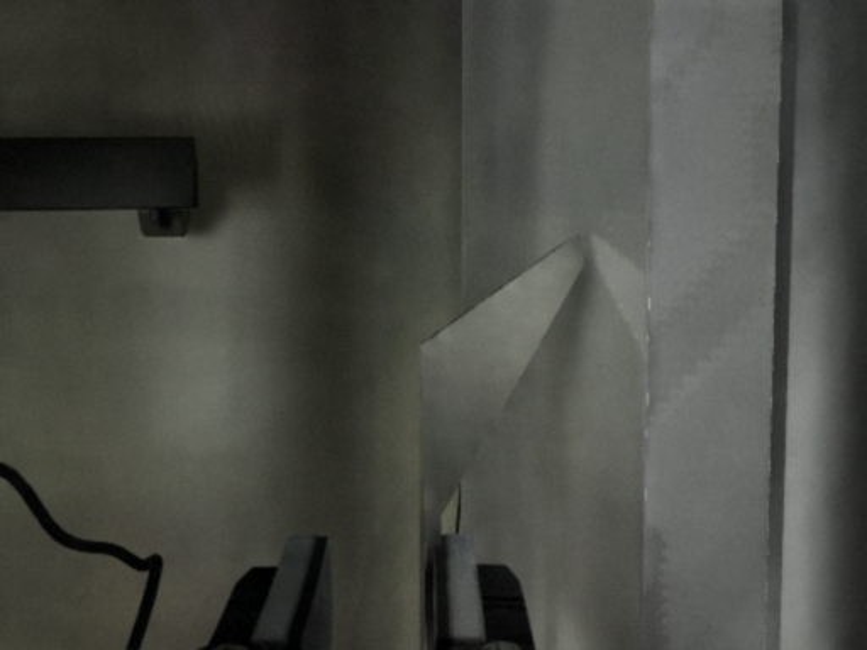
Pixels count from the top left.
<question>Which of the spot at pixel (497, 456) or the spot at pixel (481, 498) is nearest the gripper's fingertips? Answer in JSON.</question>
<answer>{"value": "spot at pixel (497, 456)"}</answer>
<question>Lateral shift needed to align the end effector with the spot at pixel (498, 205)? Answer in cm. Answer in JSON. Positive means right.</question>
<answer>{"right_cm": 2.4}</answer>
<question>Checking: how far is the spot at pixel (498, 205) from my camera right now? Answer in cm. Answer in JSON.</question>
<answer>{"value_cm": 23.6}</answer>
